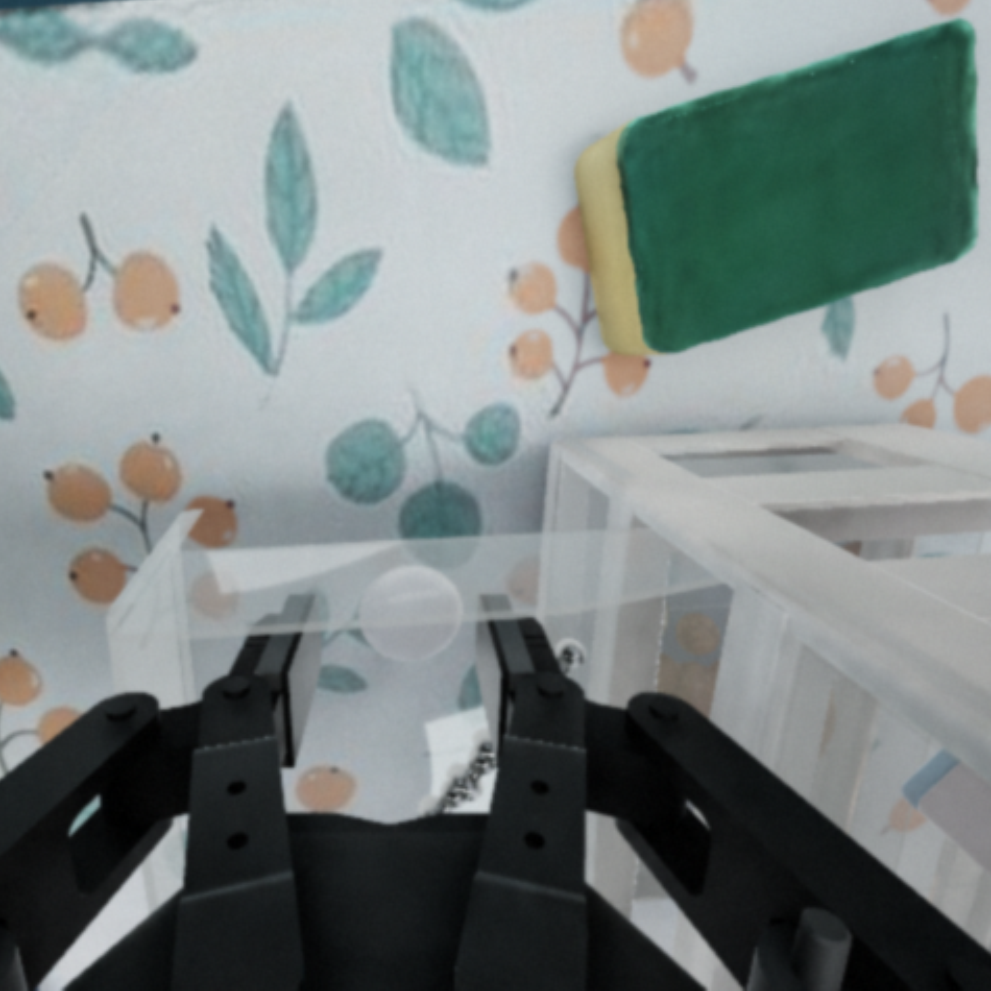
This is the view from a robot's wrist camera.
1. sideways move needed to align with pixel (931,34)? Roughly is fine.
right: 6 inches
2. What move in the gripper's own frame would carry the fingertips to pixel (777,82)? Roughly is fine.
right: 4 inches, up: 5 inches, forward: 3 inches
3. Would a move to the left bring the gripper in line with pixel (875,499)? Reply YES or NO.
NO
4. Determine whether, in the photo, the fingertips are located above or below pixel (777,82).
below
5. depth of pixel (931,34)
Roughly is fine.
7 inches
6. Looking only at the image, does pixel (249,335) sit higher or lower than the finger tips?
higher
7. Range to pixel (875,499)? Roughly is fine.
7 inches
